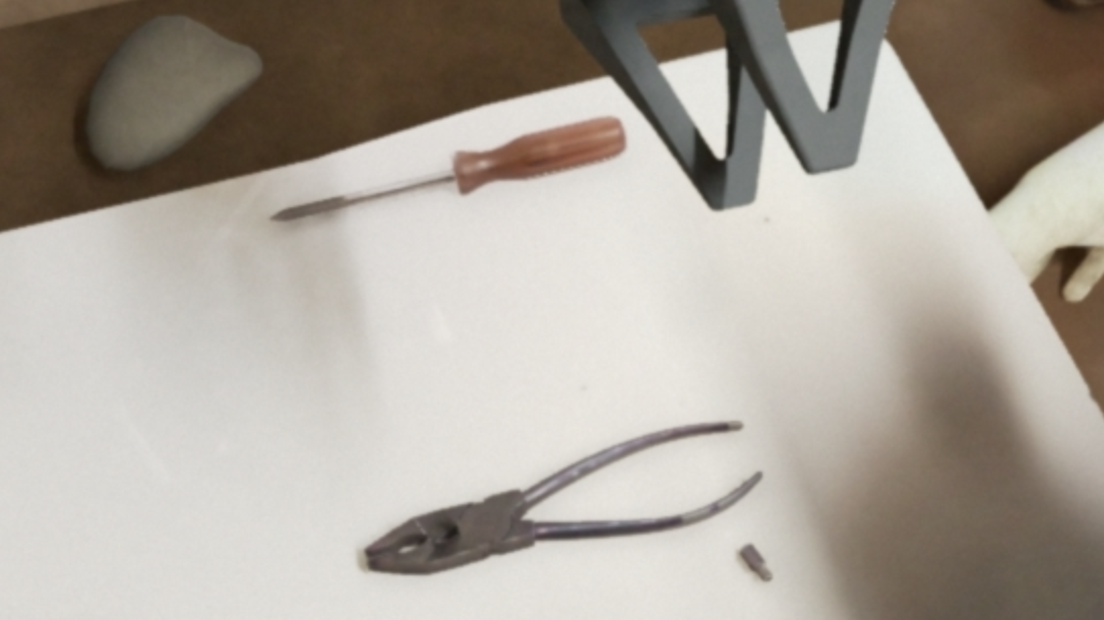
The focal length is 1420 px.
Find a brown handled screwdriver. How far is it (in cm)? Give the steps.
Position in the image: (596, 149)
Endpoints: (270, 219), (625, 133)
Size in the image = sqrt((625 - 270)^2 + (219 - 133)^2) = 365 px
True size ≈ 18.8 cm
Distance = focal length * true size / size in the image = 1420 * 18.8 / 365 = 73.1 cm
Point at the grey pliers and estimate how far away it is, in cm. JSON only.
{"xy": [464, 537], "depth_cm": 61.7}
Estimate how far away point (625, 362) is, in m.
0.676
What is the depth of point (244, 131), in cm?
200.8
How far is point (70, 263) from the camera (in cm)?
74.0
